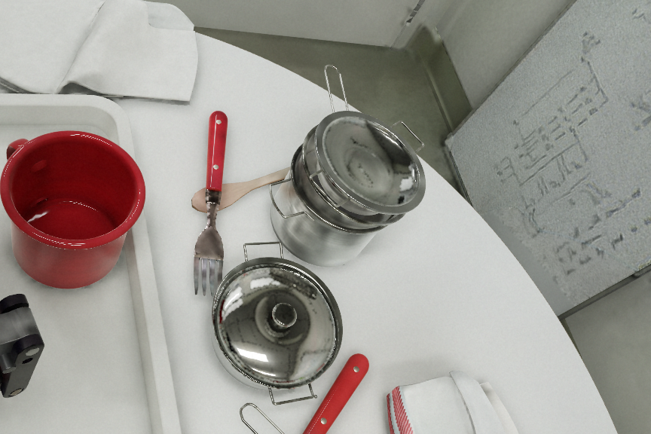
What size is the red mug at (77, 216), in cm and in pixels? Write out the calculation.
Actual size ≈ 11.0 cm
Endpoints: (60, 131), (91, 283)
Apparent size = √((91 − 60)² + (283 − 131)²) = 155 px
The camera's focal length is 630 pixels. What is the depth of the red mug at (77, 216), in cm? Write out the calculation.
Distance from the camera = focal length × actual size ÷ apparent size = 630 × 11.0 ÷ 155 = 44.7 cm
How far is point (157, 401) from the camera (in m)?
0.411
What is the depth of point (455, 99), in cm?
178.5
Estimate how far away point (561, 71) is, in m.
1.398
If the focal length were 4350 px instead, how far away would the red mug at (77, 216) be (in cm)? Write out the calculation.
Distance from the camera = focal length × actual size ÷ apparent size = 4350 × 11.0 ÷ 155 = 308.7 cm
